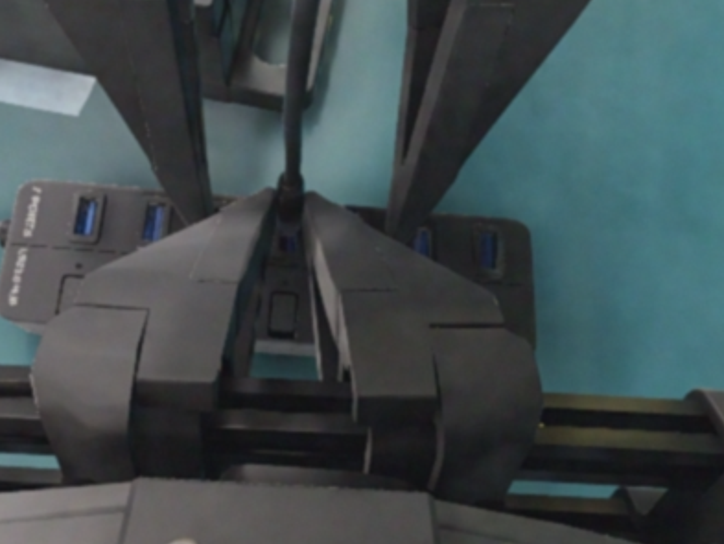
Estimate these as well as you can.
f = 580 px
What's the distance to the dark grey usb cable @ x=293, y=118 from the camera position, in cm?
Approximately 10.5 cm

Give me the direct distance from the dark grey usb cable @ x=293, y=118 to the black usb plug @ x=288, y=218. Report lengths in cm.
Approximately 5.3 cm

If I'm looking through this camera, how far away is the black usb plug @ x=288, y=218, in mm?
Approximately 156 mm

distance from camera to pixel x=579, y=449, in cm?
Approximately 9.0 cm

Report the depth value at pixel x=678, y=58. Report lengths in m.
Approximately 0.257 m

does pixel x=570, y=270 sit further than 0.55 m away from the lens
No

